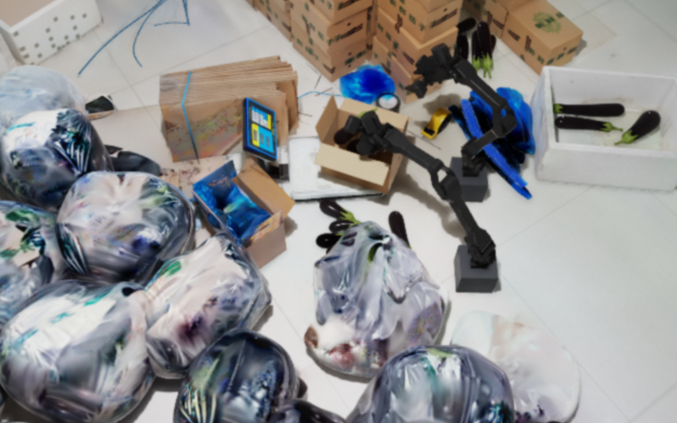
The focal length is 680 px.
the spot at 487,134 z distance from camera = 2.5 m
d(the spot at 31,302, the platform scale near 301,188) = 1.1 m
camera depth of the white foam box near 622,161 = 2.8 m
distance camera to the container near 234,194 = 2.7 m
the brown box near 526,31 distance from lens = 3.2 m
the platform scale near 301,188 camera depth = 2.8 m
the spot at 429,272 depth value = 2.7 m
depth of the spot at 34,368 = 2.1 m
